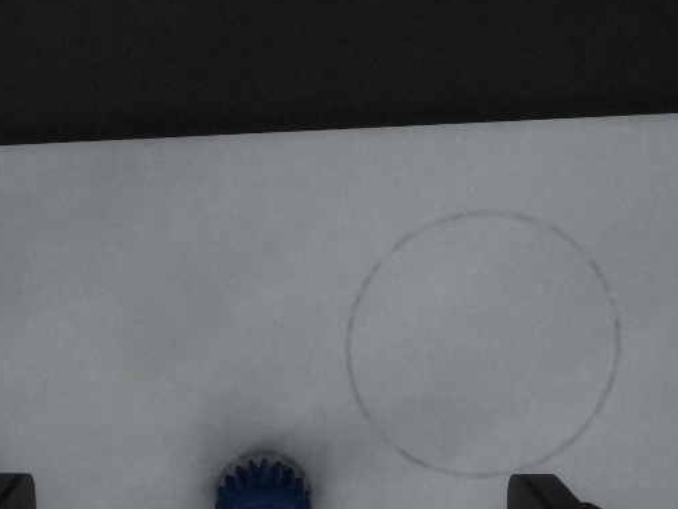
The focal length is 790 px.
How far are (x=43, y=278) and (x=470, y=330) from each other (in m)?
0.098

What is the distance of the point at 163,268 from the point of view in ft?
0.584

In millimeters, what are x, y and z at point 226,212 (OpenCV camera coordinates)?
(-26, -9, 179)

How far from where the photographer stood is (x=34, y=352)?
176 millimetres

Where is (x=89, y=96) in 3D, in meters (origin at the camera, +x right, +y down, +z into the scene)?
(-0.058, -0.036, 0.180)

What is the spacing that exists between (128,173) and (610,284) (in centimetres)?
11.1

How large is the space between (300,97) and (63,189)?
58 mm

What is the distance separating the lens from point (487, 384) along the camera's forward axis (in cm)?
18.8

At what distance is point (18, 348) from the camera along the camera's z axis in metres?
0.176

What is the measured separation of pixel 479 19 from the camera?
18.8 centimetres

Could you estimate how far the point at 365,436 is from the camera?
18.6cm

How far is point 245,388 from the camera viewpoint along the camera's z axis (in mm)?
182

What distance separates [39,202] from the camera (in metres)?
0.174

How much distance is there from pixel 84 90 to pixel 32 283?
0.150ft

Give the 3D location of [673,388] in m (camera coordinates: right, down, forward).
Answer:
(0.075, 0.031, 0.192)

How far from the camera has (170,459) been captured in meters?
0.181
